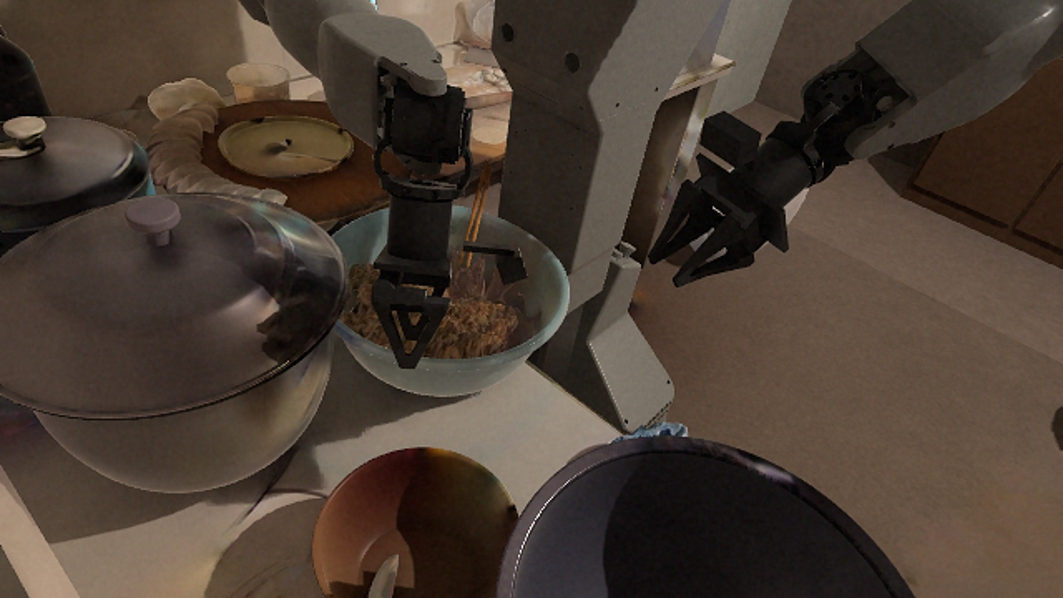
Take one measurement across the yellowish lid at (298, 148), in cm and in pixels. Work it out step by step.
True span ≈ 20.4 cm
Opposite edges: (219, 148), (353, 148)
Span in the image = 353 − 219 = 134 px
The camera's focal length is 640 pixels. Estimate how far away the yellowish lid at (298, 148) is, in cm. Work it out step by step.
Distance = focal length × true span ÷ span in the image = 640 × 20.4 ÷ 134 = 97.4 cm
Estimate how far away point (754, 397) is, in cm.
210.0
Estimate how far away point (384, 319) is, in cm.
56.5
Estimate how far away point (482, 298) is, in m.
0.97
